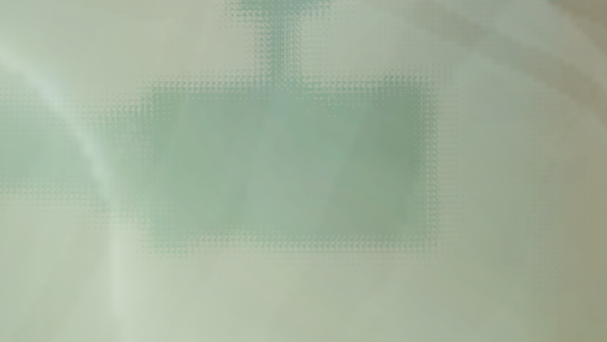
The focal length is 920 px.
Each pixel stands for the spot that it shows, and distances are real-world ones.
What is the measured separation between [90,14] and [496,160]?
0.308 ft

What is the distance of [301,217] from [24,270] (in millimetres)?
64

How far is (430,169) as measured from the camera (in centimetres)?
20.4

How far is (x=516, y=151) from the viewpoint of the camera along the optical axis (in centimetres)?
20.3

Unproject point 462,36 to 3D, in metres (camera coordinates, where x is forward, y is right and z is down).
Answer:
(0.197, 0.034, -0.029)

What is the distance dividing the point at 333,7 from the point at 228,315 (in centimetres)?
7.3

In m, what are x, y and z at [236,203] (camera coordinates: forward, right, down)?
(0.204, -0.015, 0.007)

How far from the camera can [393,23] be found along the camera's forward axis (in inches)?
7.73

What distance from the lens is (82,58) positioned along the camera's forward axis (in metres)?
0.196

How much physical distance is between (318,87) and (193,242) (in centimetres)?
4.5

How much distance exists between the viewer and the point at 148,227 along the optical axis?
0.205m

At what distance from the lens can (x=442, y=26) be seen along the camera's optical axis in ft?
0.645

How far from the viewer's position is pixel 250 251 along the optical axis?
20.7 cm

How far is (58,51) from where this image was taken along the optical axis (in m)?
0.196

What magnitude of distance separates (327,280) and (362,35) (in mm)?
56

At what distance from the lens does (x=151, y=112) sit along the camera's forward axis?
199 mm

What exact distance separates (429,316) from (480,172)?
35 millimetres

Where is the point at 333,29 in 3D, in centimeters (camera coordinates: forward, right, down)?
(19.6, 0.6, -3.0)
